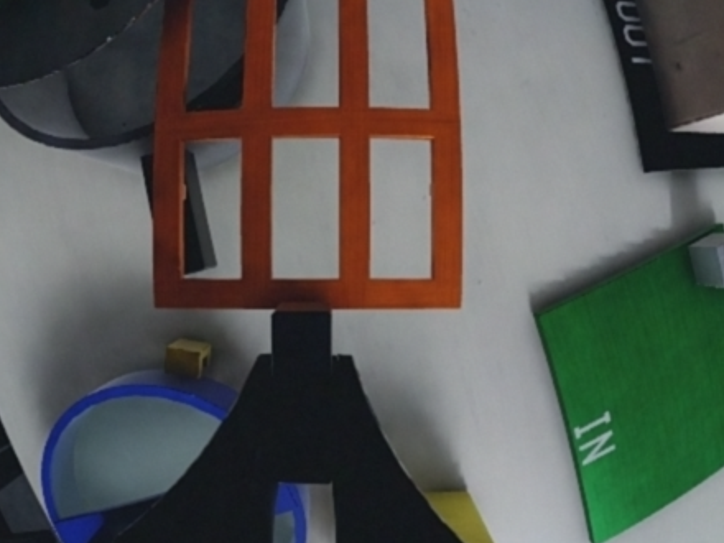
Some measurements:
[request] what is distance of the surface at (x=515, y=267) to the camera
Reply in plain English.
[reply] Relative to the camera, the surface at (x=515, y=267) sits at a depth of 224 millimetres.
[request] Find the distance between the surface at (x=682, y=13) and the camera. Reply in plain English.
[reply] The surface at (x=682, y=13) sits 177 millimetres from the camera.
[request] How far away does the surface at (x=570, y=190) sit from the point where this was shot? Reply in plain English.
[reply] The surface at (x=570, y=190) has a depth from the camera of 223 millimetres.
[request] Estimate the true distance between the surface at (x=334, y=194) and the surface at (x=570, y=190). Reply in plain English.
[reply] The distance of the surface at (x=334, y=194) from the surface at (x=570, y=190) is about 116 millimetres.
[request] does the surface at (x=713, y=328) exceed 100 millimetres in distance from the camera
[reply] Yes
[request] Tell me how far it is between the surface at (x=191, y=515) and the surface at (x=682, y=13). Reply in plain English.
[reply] The 3D distance between the surface at (x=191, y=515) and the surface at (x=682, y=13) comes to 271 millimetres.
